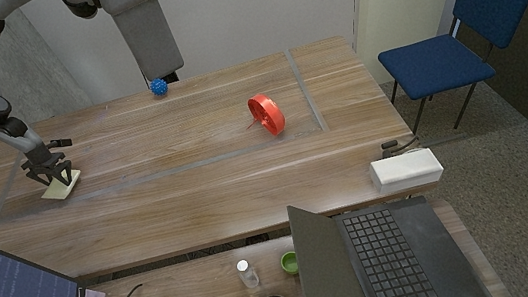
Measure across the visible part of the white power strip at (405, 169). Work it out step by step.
Physical span ≈ 7.9 cm
Opposite edges: (401, 154), (410, 187)
Apparent span = √((410 - 401)² + (187 - 154)²) = 34 px
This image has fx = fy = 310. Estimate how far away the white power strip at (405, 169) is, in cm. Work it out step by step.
Depth = focal length × physical span / apparent span = 310 × 7.9 / 34 = 72.0 cm
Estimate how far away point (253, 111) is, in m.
0.957
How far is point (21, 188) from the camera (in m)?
1.001
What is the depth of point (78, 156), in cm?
104.1
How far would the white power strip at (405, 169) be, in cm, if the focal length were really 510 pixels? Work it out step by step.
Depth = focal length × physical span / apparent span = 510 × 7.9 / 34 = 118.5 cm
